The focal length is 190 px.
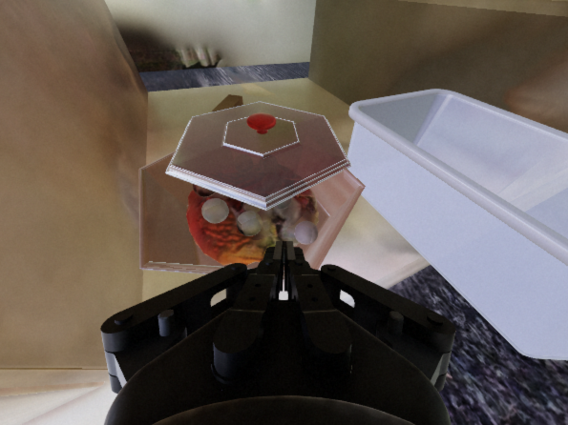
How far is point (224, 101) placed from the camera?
45.0 centimetres

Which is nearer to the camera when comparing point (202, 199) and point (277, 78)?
point (202, 199)

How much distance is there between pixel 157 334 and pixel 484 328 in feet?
1.262

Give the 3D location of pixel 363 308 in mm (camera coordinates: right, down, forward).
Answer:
(36, 43, 85)

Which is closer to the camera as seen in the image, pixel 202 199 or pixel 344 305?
pixel 344 305

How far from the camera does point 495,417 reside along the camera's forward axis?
19.9 cm

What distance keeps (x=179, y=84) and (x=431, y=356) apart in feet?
3.384

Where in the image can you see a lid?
[294,158]

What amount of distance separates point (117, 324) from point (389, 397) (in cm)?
8.5

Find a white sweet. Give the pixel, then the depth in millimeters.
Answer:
[219, 212], 191 millimeters

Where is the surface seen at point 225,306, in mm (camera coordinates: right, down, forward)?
(-31, 51, 104)

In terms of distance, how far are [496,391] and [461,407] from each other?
52 mm

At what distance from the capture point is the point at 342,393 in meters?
0.047

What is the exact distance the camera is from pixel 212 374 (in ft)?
0.169

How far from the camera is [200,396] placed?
0.047 metres

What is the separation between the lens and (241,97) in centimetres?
47.0

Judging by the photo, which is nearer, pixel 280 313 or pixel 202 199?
pixel 280 313

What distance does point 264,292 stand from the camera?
76 mm

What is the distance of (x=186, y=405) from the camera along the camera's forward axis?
1.77 inches
